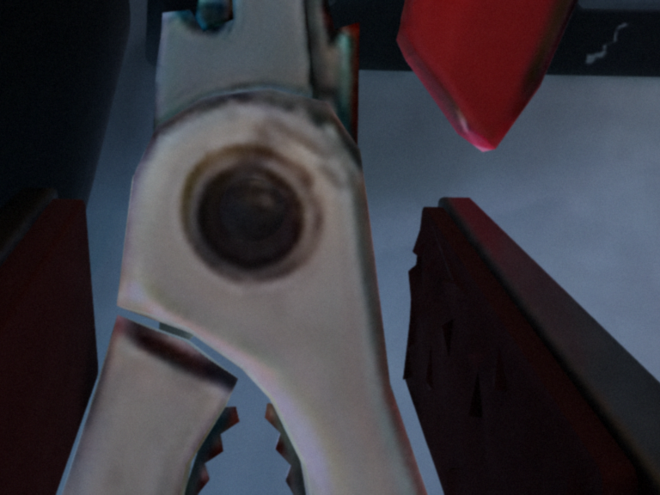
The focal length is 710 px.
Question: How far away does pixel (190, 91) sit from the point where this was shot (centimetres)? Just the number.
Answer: 8.3

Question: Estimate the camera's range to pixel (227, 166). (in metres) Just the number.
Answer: 0.078

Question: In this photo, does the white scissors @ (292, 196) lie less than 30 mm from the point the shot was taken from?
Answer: No

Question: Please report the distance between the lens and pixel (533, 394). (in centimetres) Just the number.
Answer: 4.6

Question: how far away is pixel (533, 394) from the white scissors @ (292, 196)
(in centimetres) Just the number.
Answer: 3.9

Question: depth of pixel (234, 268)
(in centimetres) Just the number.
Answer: 7.6

